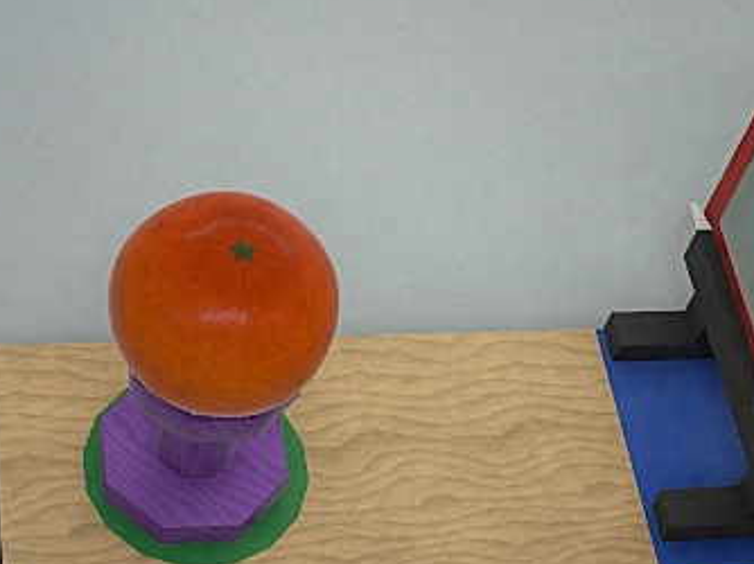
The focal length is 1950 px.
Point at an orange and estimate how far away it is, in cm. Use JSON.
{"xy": [215, 332], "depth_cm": 58.8}
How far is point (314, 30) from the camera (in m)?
0.854
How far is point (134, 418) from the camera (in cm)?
69.0
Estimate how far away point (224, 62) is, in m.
0.831
